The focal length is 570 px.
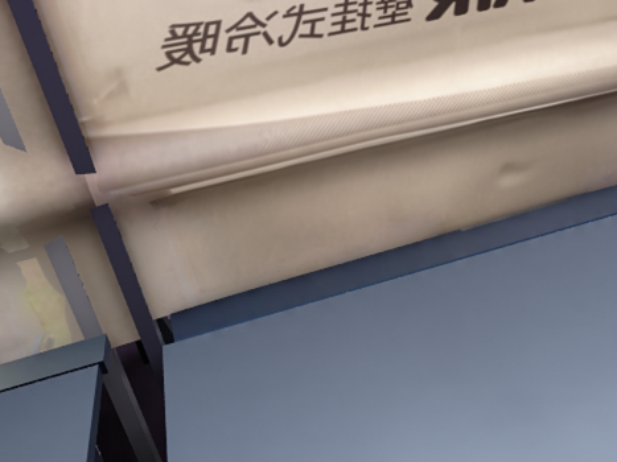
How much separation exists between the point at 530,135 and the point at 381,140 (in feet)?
0.60

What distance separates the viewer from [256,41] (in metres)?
0.53

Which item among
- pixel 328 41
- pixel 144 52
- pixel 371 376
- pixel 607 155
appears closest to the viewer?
pixel 371 376

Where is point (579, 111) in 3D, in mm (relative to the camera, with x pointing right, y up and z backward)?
(307, 136, -649)

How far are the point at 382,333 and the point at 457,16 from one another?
1.060 feet

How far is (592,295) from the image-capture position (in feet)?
1.73

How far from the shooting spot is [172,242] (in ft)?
1.93

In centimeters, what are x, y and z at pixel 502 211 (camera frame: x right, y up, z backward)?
(23.4, 2.3, -68.5)

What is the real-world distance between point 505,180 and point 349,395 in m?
0.34

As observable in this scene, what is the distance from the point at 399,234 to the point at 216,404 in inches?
11.58

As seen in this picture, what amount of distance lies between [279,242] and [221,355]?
144mm

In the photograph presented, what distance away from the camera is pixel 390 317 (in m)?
0.55

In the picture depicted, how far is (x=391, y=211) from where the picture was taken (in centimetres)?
64.4

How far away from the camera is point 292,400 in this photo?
0.47 m

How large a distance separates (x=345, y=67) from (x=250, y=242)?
20.4 cm

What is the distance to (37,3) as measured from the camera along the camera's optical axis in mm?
473

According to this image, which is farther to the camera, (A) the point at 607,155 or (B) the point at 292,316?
(A) the point at 607,155

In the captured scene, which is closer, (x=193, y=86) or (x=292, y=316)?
(x=193, y=86)

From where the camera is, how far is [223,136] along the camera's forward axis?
0.55 m

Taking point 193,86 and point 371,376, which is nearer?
point 371,376

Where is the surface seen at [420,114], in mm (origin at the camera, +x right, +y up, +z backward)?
(117, 121, -596)

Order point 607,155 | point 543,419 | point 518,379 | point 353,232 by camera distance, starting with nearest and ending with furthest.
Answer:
1. point 543,419
2. point 518,379
3. point 353,232
4. point 607,155

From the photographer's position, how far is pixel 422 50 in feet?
1.90
